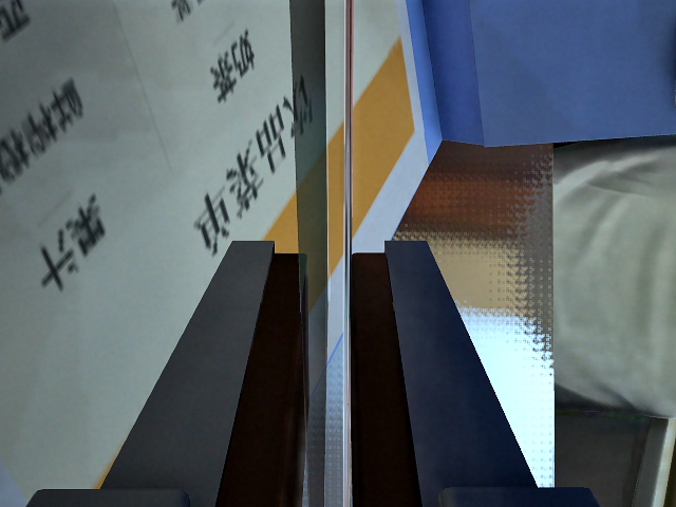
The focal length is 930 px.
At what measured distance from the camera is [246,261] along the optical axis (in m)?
0.08

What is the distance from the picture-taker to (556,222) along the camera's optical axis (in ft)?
4.35

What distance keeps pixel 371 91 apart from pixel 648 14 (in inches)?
3.96

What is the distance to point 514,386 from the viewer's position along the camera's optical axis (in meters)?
0.55

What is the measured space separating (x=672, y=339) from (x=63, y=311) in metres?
1.31

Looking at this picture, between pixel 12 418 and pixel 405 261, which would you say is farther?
pixel 12 418

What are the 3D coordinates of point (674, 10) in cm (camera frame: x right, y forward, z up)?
(11.2, 31.0, 8.1)

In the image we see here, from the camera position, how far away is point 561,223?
1325 millimetres

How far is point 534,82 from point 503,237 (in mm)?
161

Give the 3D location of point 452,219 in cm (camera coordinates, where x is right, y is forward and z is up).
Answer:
(4.9, 40.0, 1.5)

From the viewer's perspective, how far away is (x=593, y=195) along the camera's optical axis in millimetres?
1303

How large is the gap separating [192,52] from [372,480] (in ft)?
0.54

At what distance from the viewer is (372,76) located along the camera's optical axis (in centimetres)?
29.0

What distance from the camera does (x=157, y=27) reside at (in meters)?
0.19

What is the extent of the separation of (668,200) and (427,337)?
1.30 meters

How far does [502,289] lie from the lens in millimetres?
497

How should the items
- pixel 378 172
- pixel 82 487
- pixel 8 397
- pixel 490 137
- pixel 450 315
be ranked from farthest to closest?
pixel 490 137
pixel 378 172
pixel 82 487
pixel 8 397
pixel 450 315

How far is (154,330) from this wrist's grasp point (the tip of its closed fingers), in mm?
116

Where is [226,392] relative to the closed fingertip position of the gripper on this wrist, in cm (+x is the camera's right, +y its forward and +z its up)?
(-0.6, -2.9, -0.1)

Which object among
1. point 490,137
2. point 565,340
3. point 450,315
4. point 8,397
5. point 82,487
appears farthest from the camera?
point 565,340

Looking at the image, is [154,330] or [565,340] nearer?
[154,330]

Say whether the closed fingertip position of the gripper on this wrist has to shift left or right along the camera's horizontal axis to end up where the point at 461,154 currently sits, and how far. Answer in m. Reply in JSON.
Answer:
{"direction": "right", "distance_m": 0.054}

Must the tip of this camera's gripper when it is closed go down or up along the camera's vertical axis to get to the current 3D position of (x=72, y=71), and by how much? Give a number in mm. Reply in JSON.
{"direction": "up", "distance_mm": 39}

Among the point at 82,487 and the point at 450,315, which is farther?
the point at 82,487

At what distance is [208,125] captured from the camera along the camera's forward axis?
0.676ft

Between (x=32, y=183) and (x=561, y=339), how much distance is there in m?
1.30

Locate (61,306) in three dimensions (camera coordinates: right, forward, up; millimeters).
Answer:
(-49, 167, -10)
